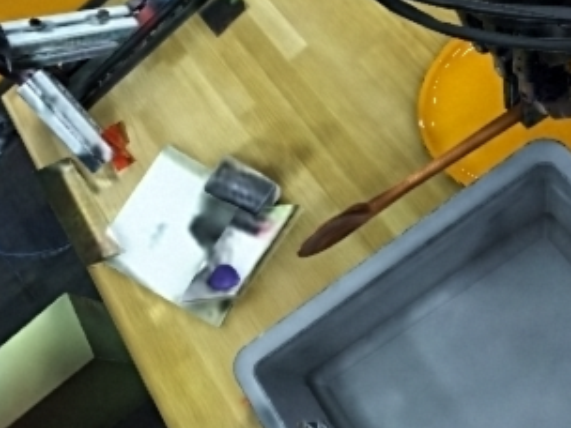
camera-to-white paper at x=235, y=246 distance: 27.3 inches
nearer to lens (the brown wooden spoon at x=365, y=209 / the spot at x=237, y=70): The brown wooden spoon at x=365, y=209
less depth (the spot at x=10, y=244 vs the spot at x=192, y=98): The spot at x=192, y=98
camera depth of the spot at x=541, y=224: 24.5 inches
